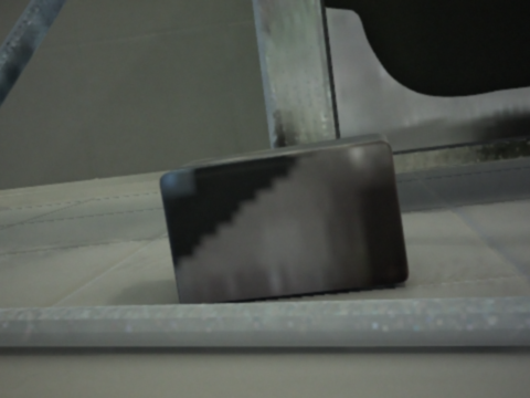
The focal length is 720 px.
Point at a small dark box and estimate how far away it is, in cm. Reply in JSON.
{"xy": [251, 197], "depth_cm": 15.4}
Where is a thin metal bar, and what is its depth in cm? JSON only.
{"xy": [99, 330], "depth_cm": 13.0}
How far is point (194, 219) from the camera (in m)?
0.156
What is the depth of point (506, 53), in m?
0.246
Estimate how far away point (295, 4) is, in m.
0.248
